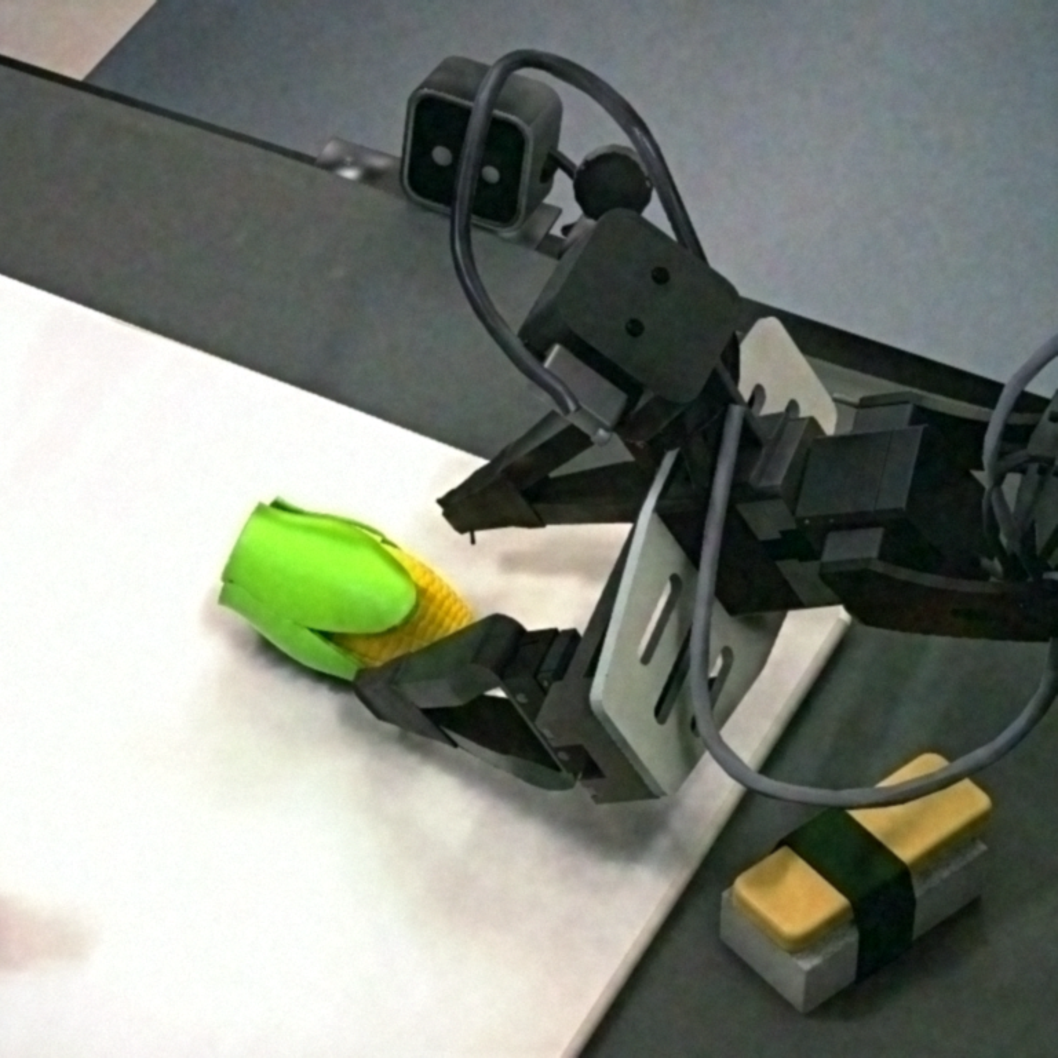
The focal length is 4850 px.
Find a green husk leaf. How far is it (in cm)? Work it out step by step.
Position in the image: (312, 593)
Opposite edges: (241, 533), (410, 618)
Size in the image = sqrt((410 - 241)^2 + (618 - 533)^2) = 189 px
True size ≈ 5.6 cm
Distance from the camera = focal length * true size / size in the image = 4850 * 5.6 / 189 = 143.7 cm
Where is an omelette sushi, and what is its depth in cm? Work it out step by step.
Position in the image: (886, 875)
Opposite edges: (745, 962), (988, 796)
Size in the image = sqrt((988 - 745)^2 + (962 - 796)^2) = 294 px
True size ≈ 8.4 cm
Distance from the camera = focal length * true size / size in the image = 4850 * 8.4 / 294 = 138.6 cm
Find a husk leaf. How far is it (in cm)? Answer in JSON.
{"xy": [298, 637], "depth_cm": 142.7}
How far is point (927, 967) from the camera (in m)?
1.38
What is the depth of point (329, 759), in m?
1.43
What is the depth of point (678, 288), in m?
1.31
